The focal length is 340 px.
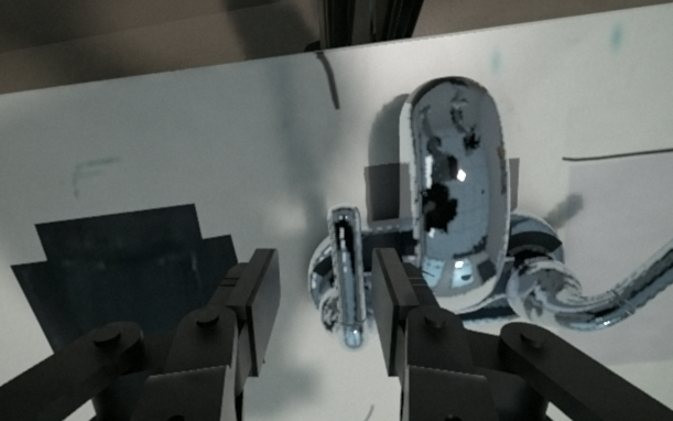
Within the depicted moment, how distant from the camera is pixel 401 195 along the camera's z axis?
0.527 feet

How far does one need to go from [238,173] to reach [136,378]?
13.1 cm

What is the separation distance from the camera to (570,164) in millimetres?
185

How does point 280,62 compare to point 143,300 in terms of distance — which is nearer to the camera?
point 280,62

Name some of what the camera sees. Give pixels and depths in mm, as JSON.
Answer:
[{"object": "chrome faucet", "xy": [467, 203], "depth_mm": 128}]

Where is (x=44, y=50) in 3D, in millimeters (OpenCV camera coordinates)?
(-700, -382, 831)

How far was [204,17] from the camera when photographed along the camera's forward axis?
0.81 m

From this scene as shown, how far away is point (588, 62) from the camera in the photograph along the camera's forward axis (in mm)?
171

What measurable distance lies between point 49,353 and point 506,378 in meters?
0.28

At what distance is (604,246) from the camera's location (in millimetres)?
199

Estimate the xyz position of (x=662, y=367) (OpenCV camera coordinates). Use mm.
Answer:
(215, 104, 225)

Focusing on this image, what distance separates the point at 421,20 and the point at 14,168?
33.34 inches

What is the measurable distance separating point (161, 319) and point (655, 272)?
0.817 ft

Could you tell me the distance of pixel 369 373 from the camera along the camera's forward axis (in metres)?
0.23

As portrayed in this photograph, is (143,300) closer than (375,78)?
No

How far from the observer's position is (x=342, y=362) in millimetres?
223

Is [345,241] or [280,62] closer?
[345,241]

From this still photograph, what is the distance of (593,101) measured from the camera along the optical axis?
0.18 m
